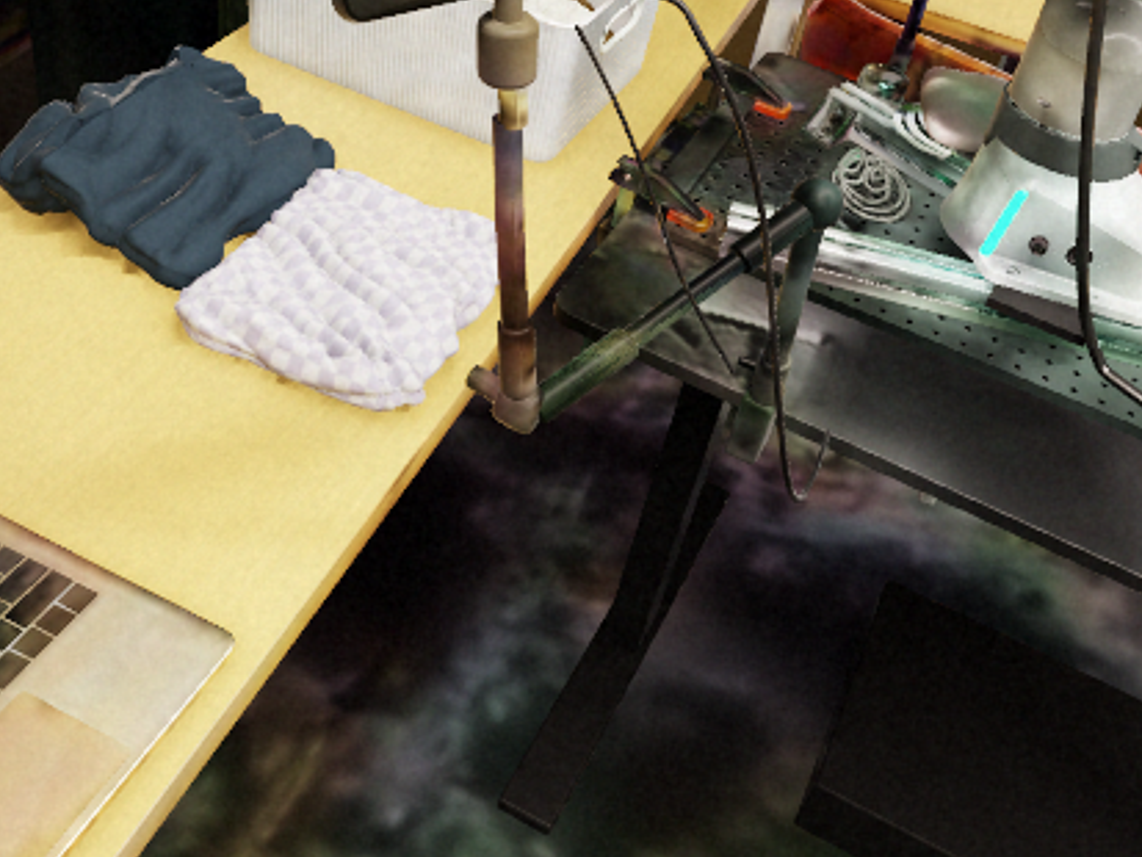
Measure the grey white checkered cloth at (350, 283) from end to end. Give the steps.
Physical size ≈ 19.5 cm
Edge pixels: (243, 241), (461, 328)
Size in pixels = sqrt((461 - 243)^2 + (328 - 241)^2) = 235 px
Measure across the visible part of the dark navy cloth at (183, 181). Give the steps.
Physical size ≈ 18.6 cm
Edge pixels: (77, 95), (245, 232)
Size in pixels = sqrt((245 - 77)^2 + (232 - 95)^2) = 217 px
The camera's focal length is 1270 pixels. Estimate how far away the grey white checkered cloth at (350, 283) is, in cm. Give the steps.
Distance = focal length * physical size / size in pixels = 1270 * 19.5 / 235 = 105.4 cm
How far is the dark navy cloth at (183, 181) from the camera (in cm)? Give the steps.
Distance = focal length * physical size / size in pixels = 1270 * 18.6 / 217 = 108.9 cm
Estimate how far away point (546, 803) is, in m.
1.504
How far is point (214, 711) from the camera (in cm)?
75.5
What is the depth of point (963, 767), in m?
1.546
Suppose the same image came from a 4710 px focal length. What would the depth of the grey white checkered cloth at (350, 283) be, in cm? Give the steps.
Distance = focal length * physical size / size in pixels = 4710 * 19.5 / 235 = 390.8 cm
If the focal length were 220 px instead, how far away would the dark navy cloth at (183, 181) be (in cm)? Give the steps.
Distance = focal length * physical size / size in pixels = 220 * 18.6 / 217 = 18.9 cm
